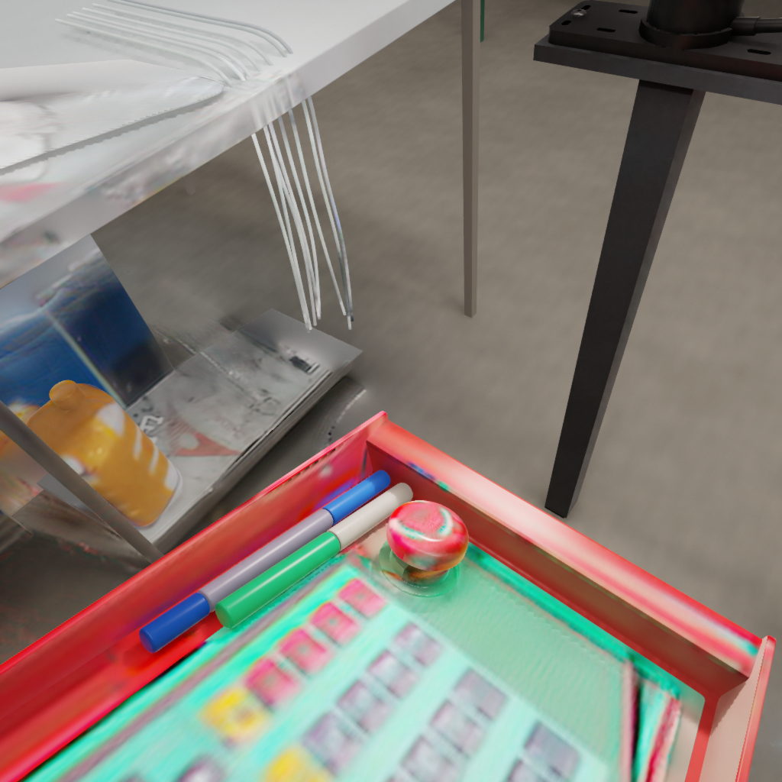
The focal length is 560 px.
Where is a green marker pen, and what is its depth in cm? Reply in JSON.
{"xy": [284, 576], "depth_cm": 22.7}
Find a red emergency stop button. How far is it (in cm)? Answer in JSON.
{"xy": [429, 522], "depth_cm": 24.6}
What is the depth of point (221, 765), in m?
0.174
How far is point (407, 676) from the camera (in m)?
0.210
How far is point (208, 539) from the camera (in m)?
0.219
